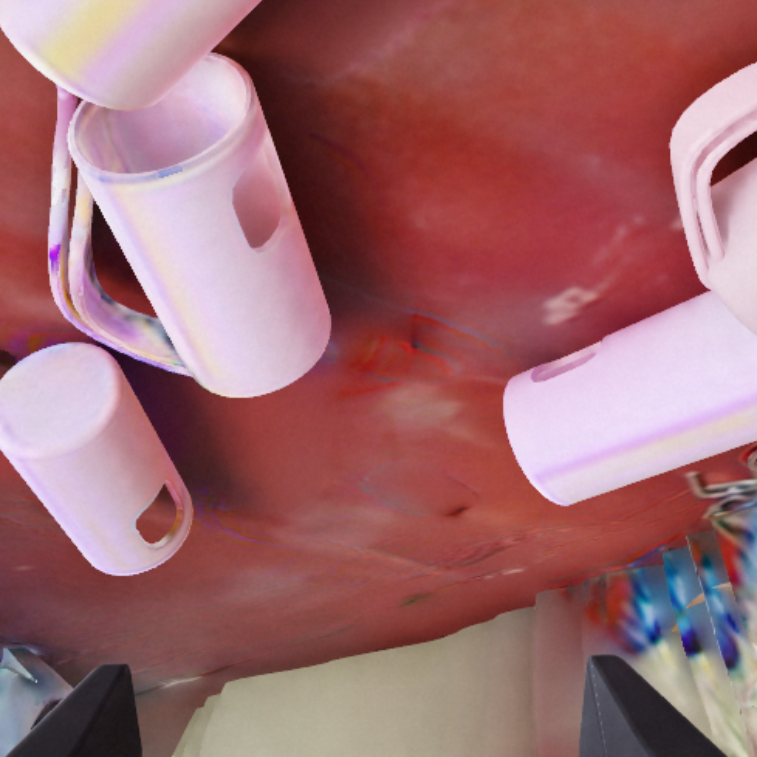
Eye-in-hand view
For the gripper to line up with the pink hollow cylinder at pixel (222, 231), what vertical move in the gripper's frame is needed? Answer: 24 millimetres up
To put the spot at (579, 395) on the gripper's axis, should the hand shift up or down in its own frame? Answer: down
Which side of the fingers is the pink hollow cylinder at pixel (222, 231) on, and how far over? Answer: 21 millimetres to the left
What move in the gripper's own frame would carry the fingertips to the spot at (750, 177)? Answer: 67 millimetres to the right, 29 millimetres up and 88 millimetres forward
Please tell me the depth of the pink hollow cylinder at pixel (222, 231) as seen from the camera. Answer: 163 millimetres
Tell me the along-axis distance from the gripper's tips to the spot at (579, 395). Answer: 106 millimetres
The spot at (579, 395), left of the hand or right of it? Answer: right
